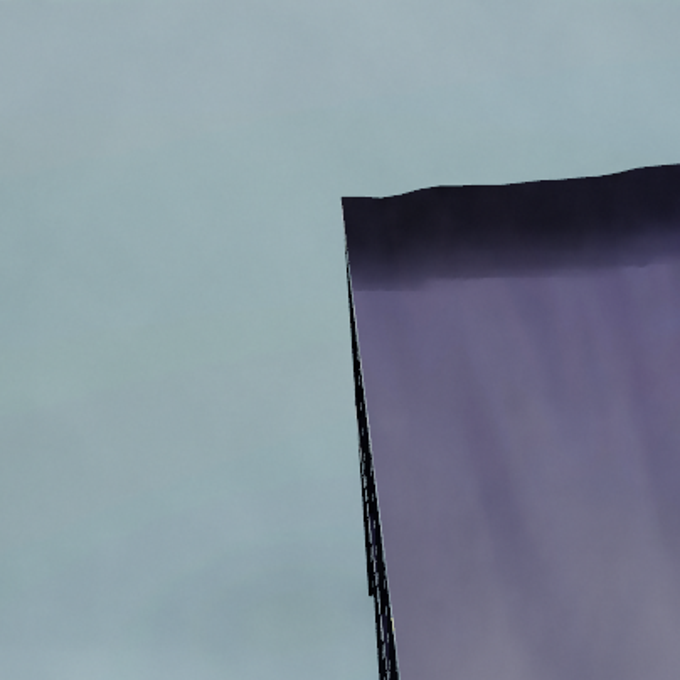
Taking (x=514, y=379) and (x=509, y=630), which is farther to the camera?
(x=514, y=379)

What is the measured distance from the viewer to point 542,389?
2.447 m

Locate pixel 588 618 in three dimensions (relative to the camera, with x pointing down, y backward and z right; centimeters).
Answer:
(17.9, -231.5, 16.0)

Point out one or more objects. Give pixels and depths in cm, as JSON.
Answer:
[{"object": "crate", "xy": [601, 611], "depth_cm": 231.7}]

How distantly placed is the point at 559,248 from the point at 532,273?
3.1 cm

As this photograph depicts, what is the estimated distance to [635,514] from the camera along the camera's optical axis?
7.761 feet

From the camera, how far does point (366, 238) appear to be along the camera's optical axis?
255.3cm

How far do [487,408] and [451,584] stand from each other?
156 mm

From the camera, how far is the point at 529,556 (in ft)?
7.714

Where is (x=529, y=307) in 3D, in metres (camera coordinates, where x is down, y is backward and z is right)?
(-0.023, -2.500, 0.131)

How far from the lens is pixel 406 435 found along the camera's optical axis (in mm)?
2424

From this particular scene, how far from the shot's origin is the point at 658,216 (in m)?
2.550

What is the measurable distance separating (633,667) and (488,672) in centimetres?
9.2

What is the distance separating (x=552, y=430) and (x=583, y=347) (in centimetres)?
7.8

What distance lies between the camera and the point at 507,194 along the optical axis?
2.578 m

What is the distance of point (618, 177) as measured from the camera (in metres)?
2.583
